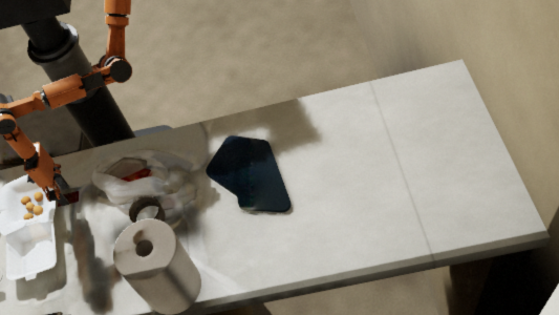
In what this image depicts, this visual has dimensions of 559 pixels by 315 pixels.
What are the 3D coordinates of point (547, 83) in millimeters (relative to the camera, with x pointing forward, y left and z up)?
(1236, -516, 143)

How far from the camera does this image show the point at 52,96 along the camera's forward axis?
1.380 m

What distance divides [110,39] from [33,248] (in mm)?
601

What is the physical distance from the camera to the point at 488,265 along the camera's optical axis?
5.115 ft

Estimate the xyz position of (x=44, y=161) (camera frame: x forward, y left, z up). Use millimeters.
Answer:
(1478, 602, -10)

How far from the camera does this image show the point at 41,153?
1469 millimetres

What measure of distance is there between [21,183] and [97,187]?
0.229 metres

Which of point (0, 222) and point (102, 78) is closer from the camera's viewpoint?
point (102, 78)

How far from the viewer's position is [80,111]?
6.384 ft

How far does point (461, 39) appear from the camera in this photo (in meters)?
1.680

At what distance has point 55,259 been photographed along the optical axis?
148.3 cm

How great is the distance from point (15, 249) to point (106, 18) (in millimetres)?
660

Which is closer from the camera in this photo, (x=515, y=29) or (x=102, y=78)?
(x=515, y=29)

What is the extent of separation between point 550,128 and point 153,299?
2.973 feet

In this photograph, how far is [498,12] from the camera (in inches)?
54.81

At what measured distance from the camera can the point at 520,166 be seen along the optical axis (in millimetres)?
1476
